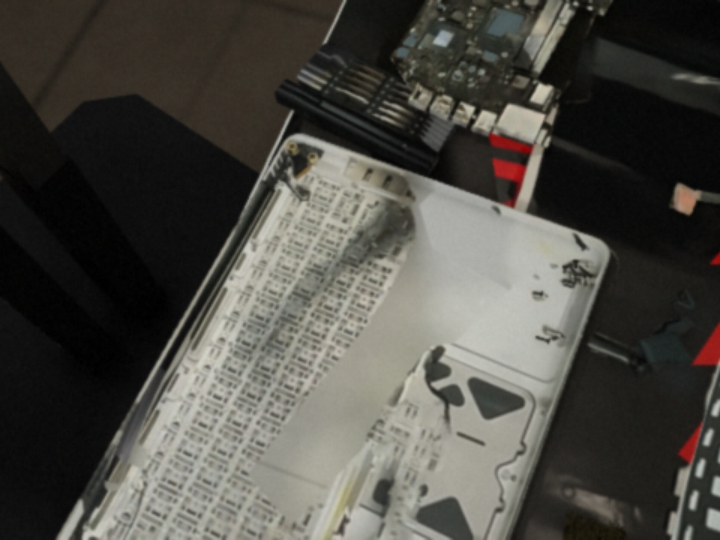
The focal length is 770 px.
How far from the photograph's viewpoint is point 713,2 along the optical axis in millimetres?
611

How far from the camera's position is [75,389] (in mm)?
1020

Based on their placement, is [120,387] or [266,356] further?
[120,387]

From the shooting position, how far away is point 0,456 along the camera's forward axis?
0.99 metres

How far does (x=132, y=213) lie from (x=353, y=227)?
69.2 centimetres

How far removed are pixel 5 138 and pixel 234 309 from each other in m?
0.32

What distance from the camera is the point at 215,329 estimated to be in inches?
19.60

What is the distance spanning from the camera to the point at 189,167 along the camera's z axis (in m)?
1.16

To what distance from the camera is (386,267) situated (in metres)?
0.51

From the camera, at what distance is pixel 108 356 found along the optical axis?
103.1cm

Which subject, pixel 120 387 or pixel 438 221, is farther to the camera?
pixel 120 387

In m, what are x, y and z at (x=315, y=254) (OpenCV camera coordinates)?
(-0.030, -0.011, 0.518)

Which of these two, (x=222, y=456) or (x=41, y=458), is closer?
(x=222, y=456)

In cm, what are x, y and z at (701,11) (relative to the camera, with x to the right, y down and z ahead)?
(26.6, -20.2, 60.8)

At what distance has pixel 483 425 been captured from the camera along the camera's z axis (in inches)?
18.33

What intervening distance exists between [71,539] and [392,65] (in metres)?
0.40

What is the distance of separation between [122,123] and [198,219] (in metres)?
0.22

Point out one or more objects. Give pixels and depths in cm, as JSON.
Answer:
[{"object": "dark motherboard", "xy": [458, 41], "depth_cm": 58.8}, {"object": "silver laptop chassis", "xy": [377, 348], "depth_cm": 48.8}]
